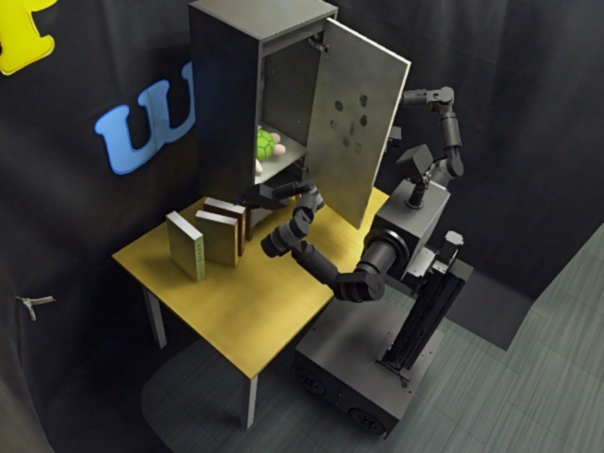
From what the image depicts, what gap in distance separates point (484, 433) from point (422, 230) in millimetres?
1430

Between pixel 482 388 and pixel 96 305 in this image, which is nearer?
pixel 96 305

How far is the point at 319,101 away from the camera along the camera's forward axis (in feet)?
5.950

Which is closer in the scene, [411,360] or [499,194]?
[411,360]

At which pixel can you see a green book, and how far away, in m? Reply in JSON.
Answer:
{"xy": [179, 241], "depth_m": 1.786}

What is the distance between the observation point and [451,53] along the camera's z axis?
221.1cm

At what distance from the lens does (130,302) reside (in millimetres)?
2381

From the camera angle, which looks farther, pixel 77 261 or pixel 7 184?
pixel 77 261

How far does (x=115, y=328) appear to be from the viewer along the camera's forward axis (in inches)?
94.30

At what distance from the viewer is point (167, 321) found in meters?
2.559

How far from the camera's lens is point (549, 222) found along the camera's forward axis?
8.284 feet

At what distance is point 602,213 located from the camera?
2.347m

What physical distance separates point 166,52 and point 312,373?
1.567m

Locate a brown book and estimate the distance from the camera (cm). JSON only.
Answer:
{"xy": [220, 247], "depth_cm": 188.0}

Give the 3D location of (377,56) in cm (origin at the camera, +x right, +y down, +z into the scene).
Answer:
(24.7, -56.1, 151.2)

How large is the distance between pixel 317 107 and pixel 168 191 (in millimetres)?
813

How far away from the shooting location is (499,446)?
2.321 meters

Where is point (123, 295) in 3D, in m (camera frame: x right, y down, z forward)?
(-0.892, 0.346, 2.288)

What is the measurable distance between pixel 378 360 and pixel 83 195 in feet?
4.859
